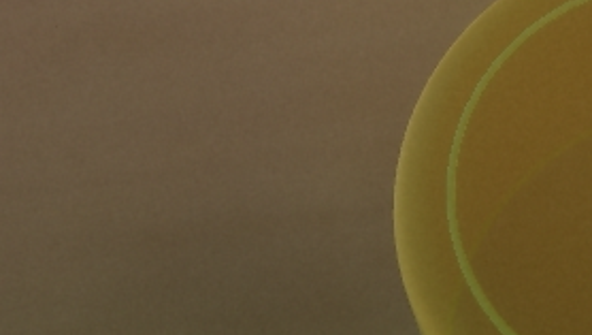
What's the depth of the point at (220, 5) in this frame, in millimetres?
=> Its depth is about 262 mm.
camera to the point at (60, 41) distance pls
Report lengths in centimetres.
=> 26.9 cm from the camera.
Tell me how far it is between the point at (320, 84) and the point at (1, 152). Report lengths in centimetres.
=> Best guess: 5.7 cm.
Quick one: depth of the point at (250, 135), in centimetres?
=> It's roughly 25.3 cm from the lens.
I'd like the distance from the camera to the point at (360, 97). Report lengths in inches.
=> Roughly 9.8 in.
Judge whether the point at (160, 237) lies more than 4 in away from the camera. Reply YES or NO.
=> YES
